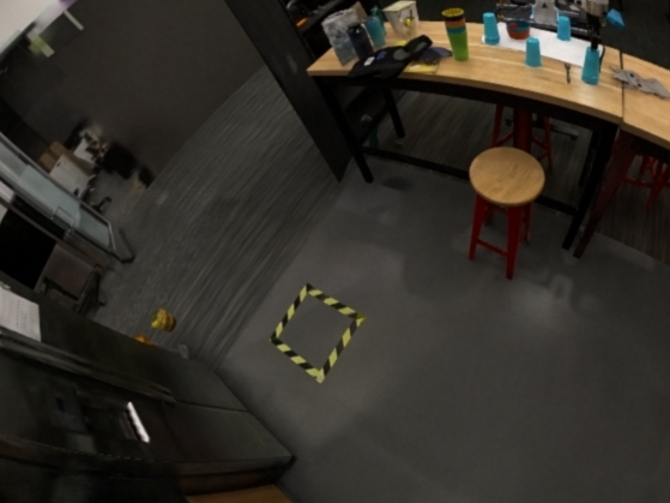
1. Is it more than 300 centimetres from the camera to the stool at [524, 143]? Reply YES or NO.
NO.
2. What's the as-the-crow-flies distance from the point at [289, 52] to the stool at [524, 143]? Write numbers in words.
One hundred fifty centimetres.
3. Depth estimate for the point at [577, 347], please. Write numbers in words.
One hundred twenty-five centimetres.
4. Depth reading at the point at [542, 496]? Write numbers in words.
Ninety-seven centimetres.
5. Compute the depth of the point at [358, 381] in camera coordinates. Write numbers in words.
One hundred sixty-eight centimetres.
